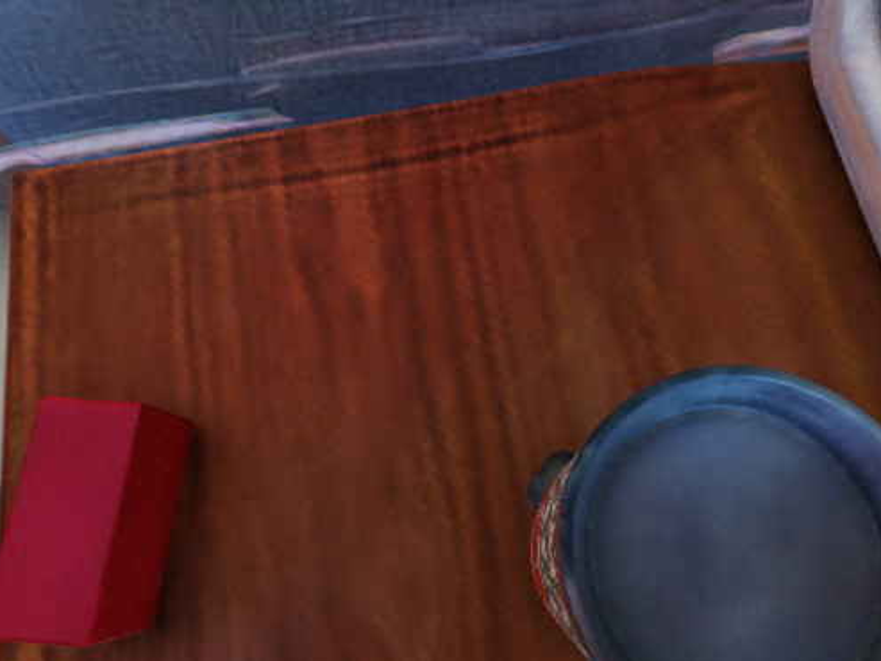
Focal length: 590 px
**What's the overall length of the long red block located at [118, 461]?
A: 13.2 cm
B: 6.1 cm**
B

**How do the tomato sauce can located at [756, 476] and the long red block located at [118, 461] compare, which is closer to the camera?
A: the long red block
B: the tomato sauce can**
B

